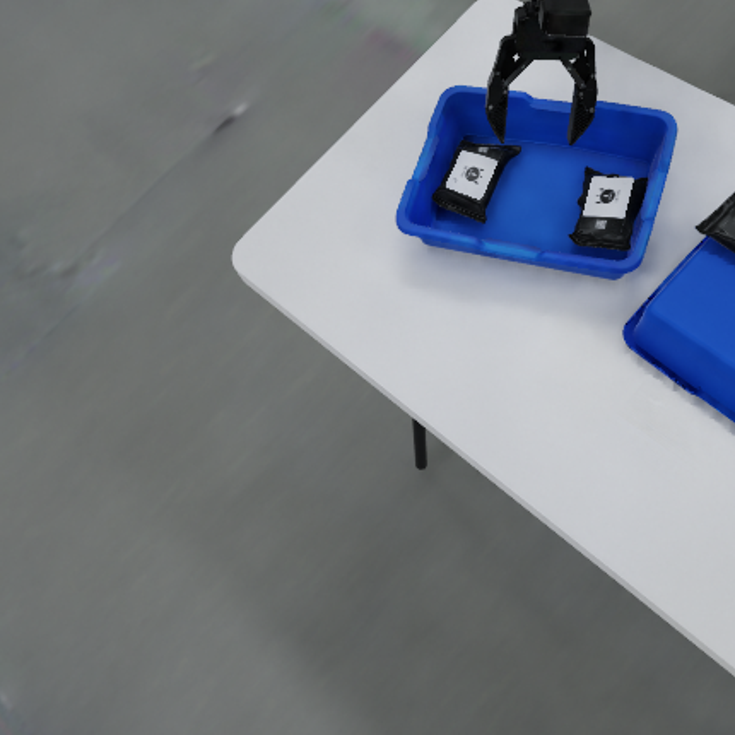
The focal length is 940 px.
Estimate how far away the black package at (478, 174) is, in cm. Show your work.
Actual span ≈ 7.1 cm
Edge pixels: (451, 161), (497, 184)
Span in pixels = √((497 − 451)² + (184 − 161)²) = 51 px
Depth = focal length × actual span ÷ span in pixels = 940 × 7.1 ÷ 51 = 130.9 cm
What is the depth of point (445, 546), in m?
1.88
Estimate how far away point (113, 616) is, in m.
1.97
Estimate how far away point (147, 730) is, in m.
1.85
